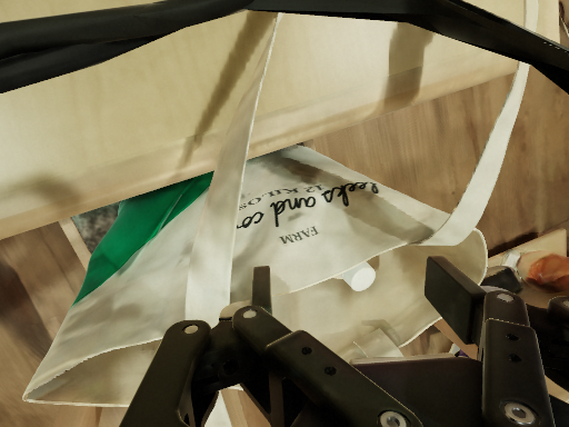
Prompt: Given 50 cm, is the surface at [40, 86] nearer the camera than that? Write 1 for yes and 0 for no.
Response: 1

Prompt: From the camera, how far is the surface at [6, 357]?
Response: 97.6 cm

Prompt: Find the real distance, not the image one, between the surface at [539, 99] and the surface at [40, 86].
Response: 154.9 cm

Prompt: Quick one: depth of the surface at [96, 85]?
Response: 22.0 cm

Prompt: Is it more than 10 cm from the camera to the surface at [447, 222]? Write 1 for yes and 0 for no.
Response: 1

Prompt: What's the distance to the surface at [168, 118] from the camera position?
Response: 23.5 cm

